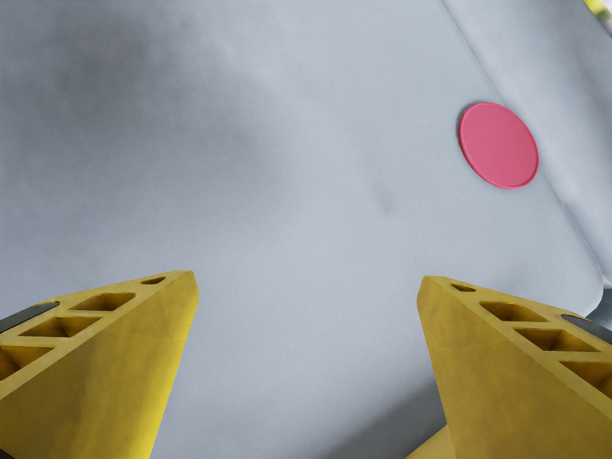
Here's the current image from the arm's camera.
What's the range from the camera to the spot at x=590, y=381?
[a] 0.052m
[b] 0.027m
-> [a] 0.052m
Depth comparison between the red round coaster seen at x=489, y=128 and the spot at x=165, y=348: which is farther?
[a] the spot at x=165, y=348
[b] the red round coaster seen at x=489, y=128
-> [b] the red round coaster seen at x=489, y=128
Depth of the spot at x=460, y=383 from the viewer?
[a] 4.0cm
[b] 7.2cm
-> [b] 7.2cm
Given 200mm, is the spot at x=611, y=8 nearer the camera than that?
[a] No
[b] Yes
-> [a] No
